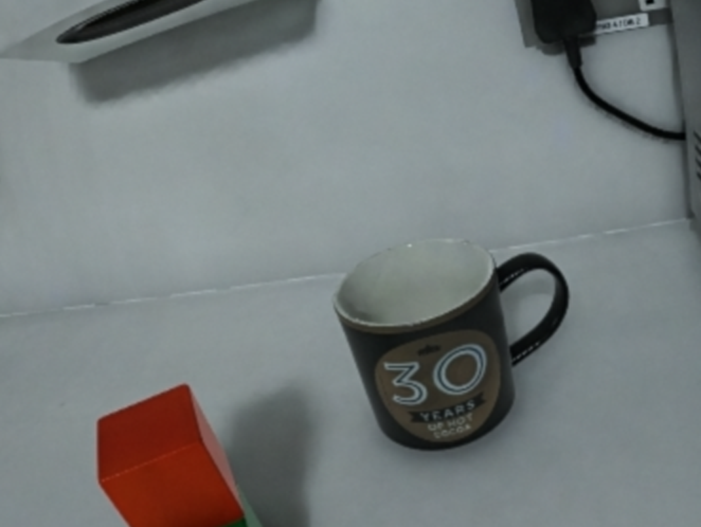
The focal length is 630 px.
Before I do anything, I need to know how wide the black mug at (425, 289) is. I need it in cm. Digits only. 12.8
Find the distance between the red cube at (152, 491) and the camera. I need it in cm. Digits only. 23.6
From where this photo was taken, how far away is the black mug at (425, 289) in cm? Digits only. 38.5
